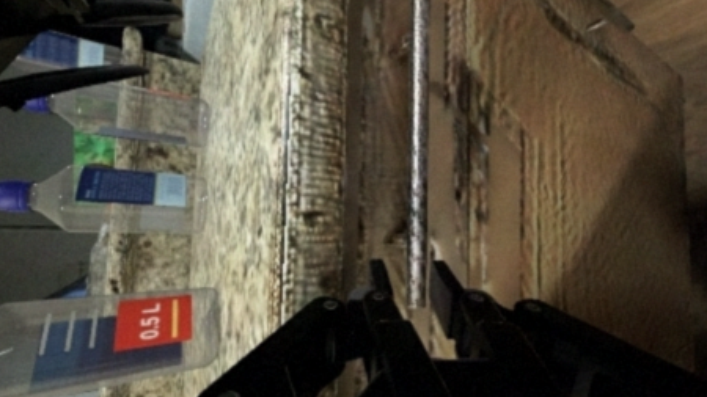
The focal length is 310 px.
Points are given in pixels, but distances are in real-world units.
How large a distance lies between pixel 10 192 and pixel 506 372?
0.427 m

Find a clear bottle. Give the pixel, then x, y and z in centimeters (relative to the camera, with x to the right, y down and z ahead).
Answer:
[84,339], at (-17.8, 9.4, 20.1)

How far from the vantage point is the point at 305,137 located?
147mm

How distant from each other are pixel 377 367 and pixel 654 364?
0.077 m

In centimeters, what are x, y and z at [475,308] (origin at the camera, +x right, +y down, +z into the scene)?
(4.5, 4.1, 11.2)

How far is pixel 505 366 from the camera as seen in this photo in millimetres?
78

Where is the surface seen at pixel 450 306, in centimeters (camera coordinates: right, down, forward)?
(4.1, 4.6, 13.0)

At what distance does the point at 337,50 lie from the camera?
159mm

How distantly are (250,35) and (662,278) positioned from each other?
0.639 metres

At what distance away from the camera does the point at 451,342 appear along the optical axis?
228 millimetres

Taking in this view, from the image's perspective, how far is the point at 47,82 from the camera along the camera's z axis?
0.199ft

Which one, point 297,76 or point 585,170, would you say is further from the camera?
point 585,170

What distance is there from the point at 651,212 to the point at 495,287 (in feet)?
1.247

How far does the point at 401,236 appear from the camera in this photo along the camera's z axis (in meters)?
0.190

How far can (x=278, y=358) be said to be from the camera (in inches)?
3.32

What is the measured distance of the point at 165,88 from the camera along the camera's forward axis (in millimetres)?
540

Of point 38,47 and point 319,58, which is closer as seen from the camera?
point 319,58

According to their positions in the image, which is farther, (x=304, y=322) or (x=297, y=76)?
(x=297, y=76)
